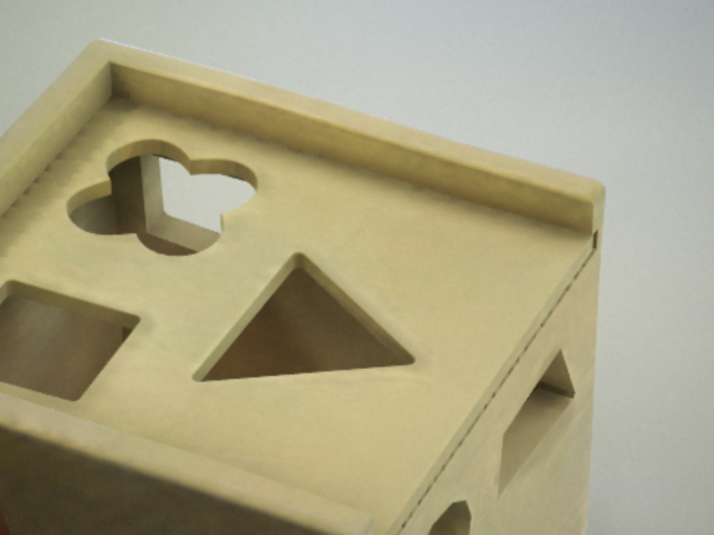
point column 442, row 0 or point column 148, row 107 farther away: point column 442, row 0
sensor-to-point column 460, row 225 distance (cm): 80
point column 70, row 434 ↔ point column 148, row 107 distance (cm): 14
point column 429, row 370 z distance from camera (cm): 76
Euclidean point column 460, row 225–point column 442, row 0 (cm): 32
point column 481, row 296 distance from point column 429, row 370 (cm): 3
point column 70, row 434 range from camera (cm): 73
